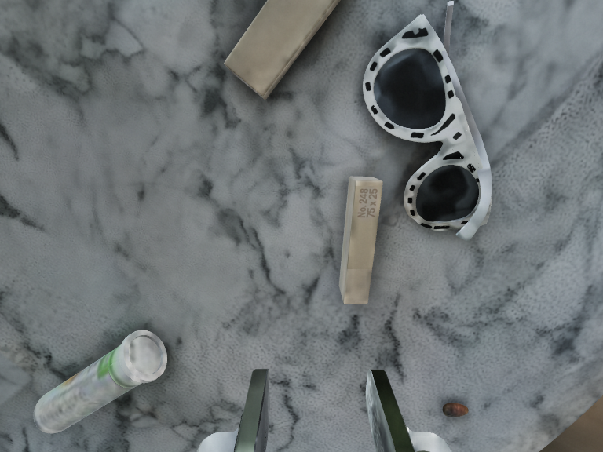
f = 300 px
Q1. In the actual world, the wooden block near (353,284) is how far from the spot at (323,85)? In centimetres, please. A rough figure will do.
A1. About 12 cm.

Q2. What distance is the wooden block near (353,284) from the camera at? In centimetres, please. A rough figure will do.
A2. The wooden block near (353,284) sits about 18 cm away.

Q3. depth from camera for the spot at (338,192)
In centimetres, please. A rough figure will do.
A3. Estimated at 19 cm.

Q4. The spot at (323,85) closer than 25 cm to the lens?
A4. Yes.

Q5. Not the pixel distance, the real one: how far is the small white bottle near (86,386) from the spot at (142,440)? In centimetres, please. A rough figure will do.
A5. The distance is about 9 cm.

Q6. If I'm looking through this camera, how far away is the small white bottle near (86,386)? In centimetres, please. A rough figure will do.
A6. Estimated at 19 cm.

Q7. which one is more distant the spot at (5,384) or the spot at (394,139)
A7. The spot at (5,384), by depth.

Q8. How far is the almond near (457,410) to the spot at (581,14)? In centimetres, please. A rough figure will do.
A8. I get 27 cm.

